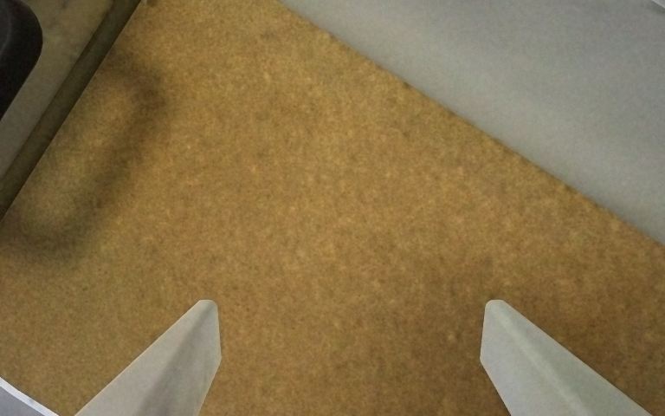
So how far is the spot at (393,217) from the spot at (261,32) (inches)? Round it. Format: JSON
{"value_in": 9}

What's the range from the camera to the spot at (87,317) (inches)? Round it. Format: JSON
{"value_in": 16}

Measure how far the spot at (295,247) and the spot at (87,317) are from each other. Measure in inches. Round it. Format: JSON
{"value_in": 9}

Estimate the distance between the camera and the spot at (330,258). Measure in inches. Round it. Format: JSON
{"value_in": 16}

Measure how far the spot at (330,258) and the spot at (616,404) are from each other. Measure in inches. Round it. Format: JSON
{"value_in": 13}

